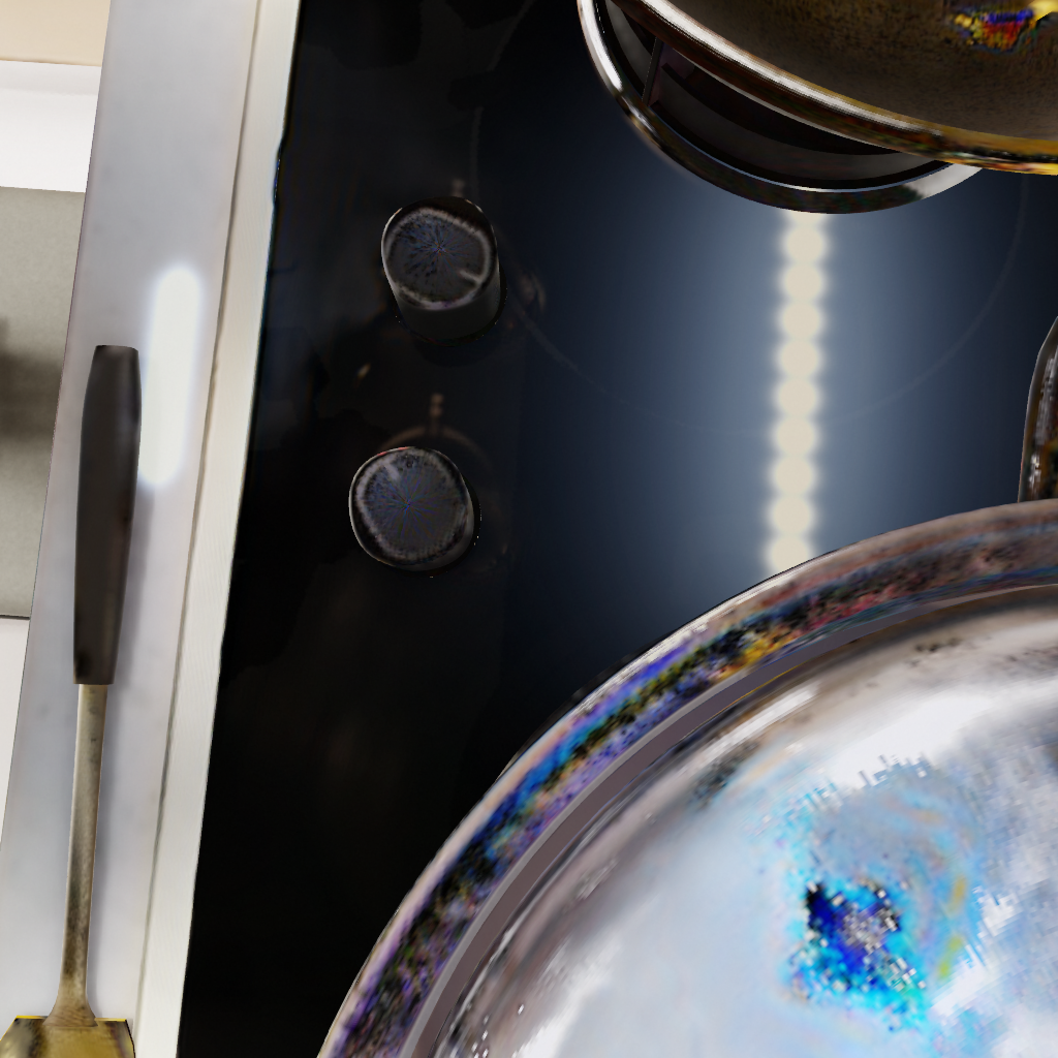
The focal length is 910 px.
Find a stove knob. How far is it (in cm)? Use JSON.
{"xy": [456, 236], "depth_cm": 33.4}
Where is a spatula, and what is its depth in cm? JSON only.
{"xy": [40, 1034], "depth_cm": 35.0}
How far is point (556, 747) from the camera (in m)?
0.147
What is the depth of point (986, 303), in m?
0.376
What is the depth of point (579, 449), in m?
0.368
